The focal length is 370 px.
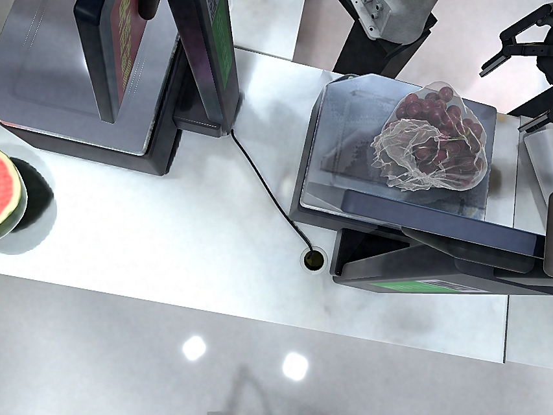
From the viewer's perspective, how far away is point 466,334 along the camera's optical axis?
2.622 feet

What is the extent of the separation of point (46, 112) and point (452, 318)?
905 millimetres

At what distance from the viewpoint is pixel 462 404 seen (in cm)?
155.0

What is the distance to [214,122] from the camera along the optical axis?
2.460ft

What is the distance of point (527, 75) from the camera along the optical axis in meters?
1.86

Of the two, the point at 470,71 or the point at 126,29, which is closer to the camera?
the point at 126,29

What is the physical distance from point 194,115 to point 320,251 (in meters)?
0.39

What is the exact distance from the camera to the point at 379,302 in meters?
0.79

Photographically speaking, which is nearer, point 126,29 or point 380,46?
point 126,29

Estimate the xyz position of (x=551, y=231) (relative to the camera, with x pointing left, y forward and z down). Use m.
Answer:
(-0.187, 0.242, 0.017)

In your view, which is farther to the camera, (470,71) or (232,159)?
(470,71)

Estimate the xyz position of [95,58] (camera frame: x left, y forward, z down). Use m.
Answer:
(0.152, 0.314, -0.126)

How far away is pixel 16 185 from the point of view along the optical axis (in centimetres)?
67.9

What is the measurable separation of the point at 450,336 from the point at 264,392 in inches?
37.15

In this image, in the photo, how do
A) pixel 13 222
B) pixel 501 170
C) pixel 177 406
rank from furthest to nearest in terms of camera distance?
pixel 177 406, pixel 501 170, pixel 13 222

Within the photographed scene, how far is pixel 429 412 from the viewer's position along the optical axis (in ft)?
5.03

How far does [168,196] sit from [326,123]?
1.209ft

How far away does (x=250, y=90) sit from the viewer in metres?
0.85

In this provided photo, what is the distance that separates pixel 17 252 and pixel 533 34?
8.028 feet

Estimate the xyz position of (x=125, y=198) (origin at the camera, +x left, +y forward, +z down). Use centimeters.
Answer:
(31.8, 78.5, -2.0)

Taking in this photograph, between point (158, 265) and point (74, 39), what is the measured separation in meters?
0.45

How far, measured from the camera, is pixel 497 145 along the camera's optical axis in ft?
2.91

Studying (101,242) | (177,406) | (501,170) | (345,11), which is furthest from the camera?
(345,11)
